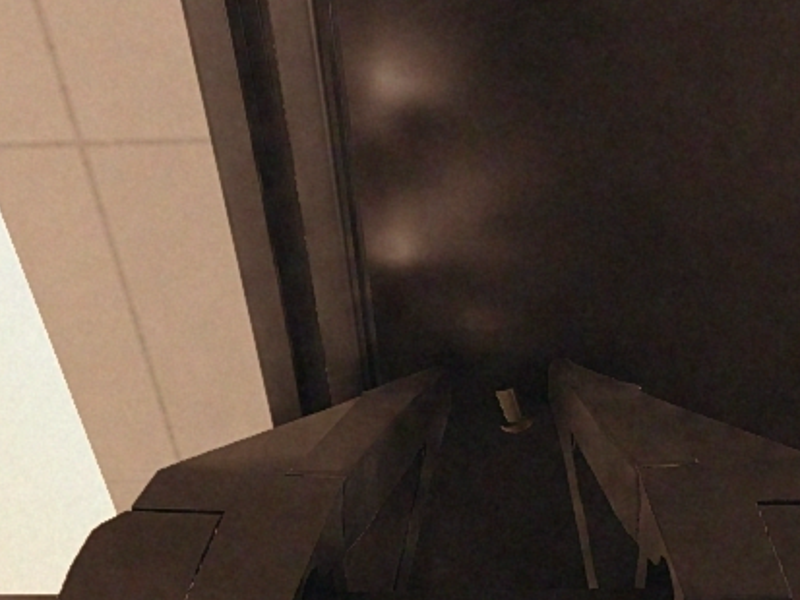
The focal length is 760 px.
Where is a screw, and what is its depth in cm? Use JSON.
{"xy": [508, 391], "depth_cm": 16.8}
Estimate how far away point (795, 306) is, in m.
0.162
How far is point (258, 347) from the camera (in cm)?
14.4
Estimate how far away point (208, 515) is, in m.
0.090
